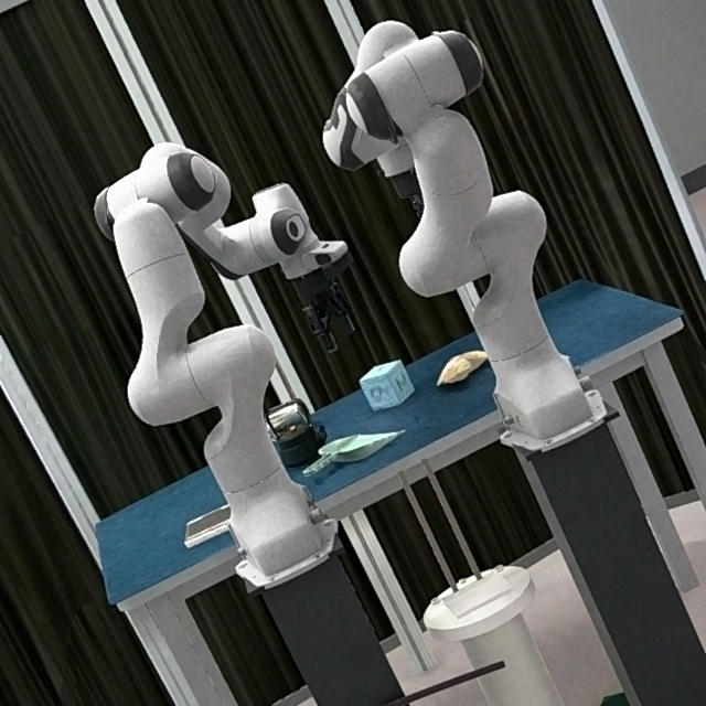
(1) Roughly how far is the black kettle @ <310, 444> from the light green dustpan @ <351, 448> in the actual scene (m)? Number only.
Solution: 0.08
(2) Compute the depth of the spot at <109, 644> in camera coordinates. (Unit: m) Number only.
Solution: 3.83
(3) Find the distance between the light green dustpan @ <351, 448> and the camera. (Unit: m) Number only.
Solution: 3.32
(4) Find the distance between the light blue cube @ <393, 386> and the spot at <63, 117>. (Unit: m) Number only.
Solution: 0.93
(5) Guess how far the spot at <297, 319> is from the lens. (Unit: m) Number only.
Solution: 3.88
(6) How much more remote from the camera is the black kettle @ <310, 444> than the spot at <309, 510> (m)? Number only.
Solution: 0.47
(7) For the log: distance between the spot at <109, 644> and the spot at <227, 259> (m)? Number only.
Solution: 1.03
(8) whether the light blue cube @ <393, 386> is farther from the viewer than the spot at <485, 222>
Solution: Yes.
